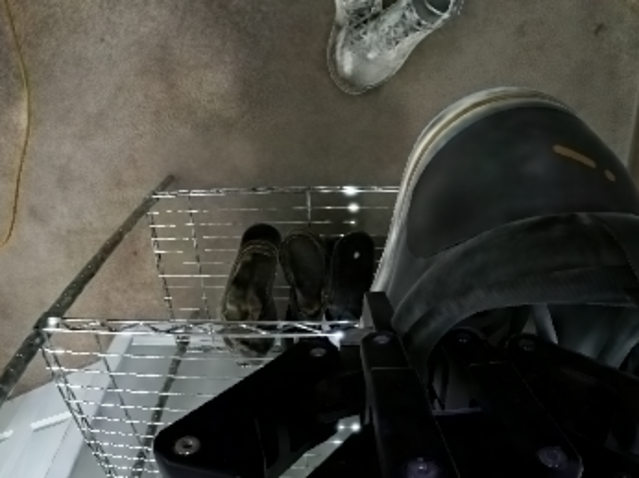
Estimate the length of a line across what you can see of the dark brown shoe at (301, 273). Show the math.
True span ≈ 9.2 cm
Edge pixels: (284, 273), (330, 273)
Span in pixels = 330 − 284 = 46 px
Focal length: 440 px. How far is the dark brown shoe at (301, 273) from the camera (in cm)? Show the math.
Depth = focal length × true span / span in pixels = 440 × 9.2 / 46 = 88.0 cm
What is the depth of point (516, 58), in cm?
84.6
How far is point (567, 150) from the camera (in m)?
0.11
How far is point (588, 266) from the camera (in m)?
0.08
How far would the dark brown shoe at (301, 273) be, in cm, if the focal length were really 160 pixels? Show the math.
Depth = focal length × true span / span in pixels = 160 × 9.2 / 46 = 32.0 cm
